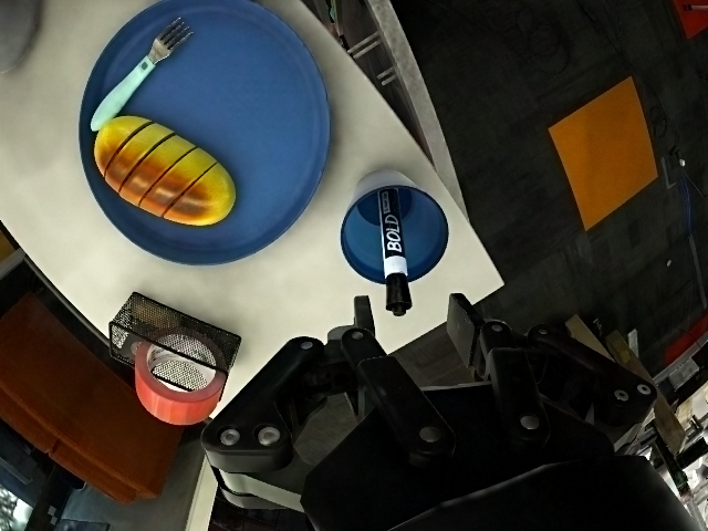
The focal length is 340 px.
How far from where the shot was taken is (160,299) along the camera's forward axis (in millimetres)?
352

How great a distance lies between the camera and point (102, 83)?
0.729 ft

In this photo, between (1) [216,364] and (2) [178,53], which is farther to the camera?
(1) [216,364]

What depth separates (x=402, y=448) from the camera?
6.9cm

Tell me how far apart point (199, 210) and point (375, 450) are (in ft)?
0.836

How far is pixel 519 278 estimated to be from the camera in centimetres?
159.8

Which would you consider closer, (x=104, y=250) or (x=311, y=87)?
(x=311, y=87)

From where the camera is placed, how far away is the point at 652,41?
94.0 cm

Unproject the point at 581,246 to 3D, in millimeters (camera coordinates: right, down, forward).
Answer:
(1200, -102, 1510)

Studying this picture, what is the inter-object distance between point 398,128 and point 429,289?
16.8cm

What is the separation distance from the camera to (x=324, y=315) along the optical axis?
365mm

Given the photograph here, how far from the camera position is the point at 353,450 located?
73 mm

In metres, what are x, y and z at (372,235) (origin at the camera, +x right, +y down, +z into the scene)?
(0.016, -0.027, 0.296)

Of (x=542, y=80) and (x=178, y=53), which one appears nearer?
(x=178, y=53)

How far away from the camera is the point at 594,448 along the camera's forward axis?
6.2cm

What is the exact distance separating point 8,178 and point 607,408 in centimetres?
57.3

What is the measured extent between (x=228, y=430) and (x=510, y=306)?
184.7cm
